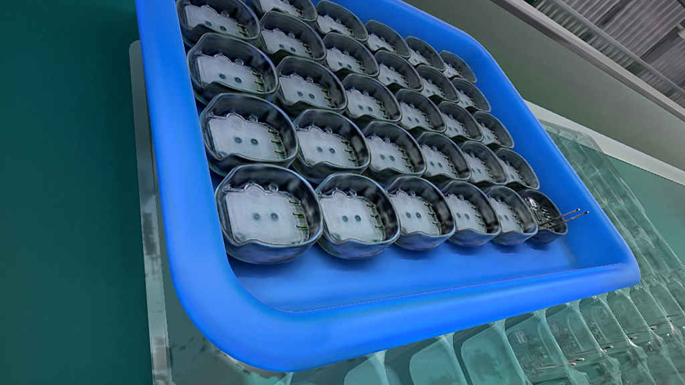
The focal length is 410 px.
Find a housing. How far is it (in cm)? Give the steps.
Position in the image: (268, 219)
Edges: (260, 163), (280, 263)
Size in pixels = sqrt((280 - 260)^2 + (263 - 163)^2) = 102 px
Real size ≈ 2.7 cm
Distance from the camera = focal length * real size / size in pixels = 410 * 2.7 / 102 = 10.9 cm
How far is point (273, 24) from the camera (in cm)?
16.5
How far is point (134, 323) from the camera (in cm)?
11.3
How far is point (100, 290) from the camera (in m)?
0.11
